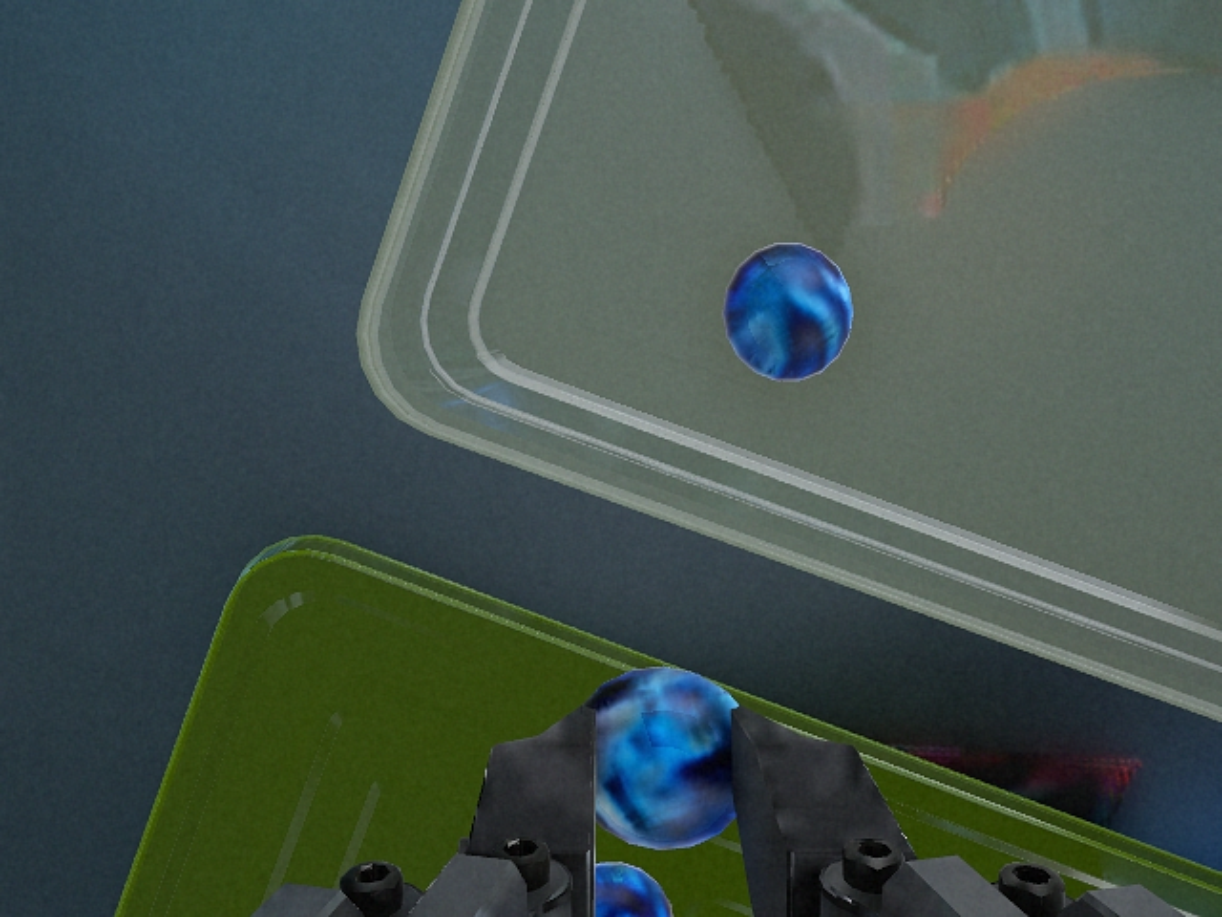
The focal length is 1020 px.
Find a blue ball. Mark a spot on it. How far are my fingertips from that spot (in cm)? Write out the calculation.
Where the fingertips would meet: pixel (660, 727), depth ≈ 16.0 cm
Blue ball: pixel (762, 304), depth ≈ 20.8 cm
Forward = object depth - fingertip depth = 20.8 - 16.0 = 4.8 cm
Right of the fingertips ≈ 2.3 cm
Down from the fingertips ≈ -7.4 cm
Straight-line distance = sqrt(forward^2 + right^2 + down^2) = sqrt(4.8^2 + 2.3^2 + (-7.4)^2) = 9.1 cm
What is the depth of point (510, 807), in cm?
10.8
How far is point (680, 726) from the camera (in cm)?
14.6
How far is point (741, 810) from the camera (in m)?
0.136
